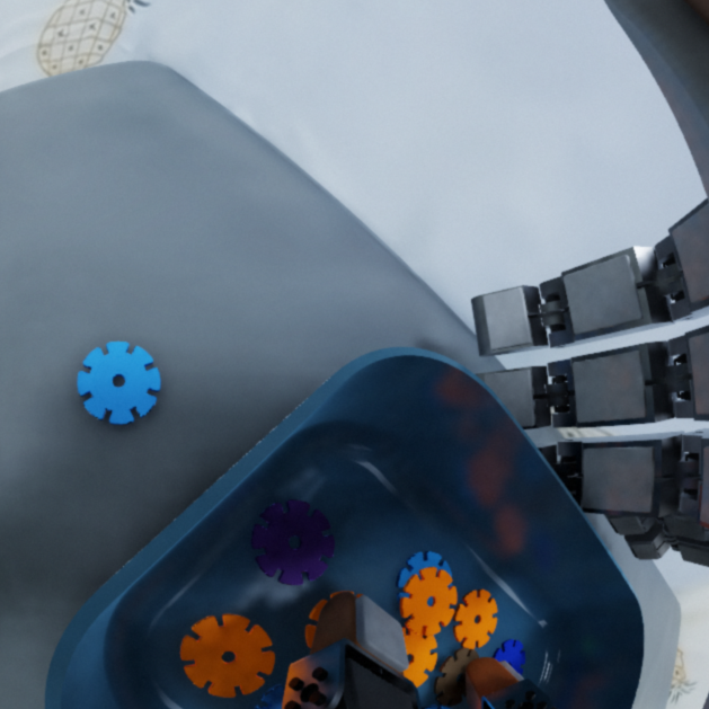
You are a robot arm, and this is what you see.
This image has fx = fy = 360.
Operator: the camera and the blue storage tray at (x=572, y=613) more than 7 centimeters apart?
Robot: yes
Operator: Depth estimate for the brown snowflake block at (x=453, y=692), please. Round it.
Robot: 11 centimeters
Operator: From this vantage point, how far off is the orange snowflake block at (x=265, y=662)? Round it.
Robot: 9 centimeters
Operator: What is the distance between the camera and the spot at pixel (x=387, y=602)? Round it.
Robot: 12 centimeters
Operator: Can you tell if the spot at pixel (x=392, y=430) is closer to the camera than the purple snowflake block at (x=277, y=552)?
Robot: no
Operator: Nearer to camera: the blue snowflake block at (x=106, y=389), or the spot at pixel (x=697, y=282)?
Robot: the spot at pixel (x=697, y=282)
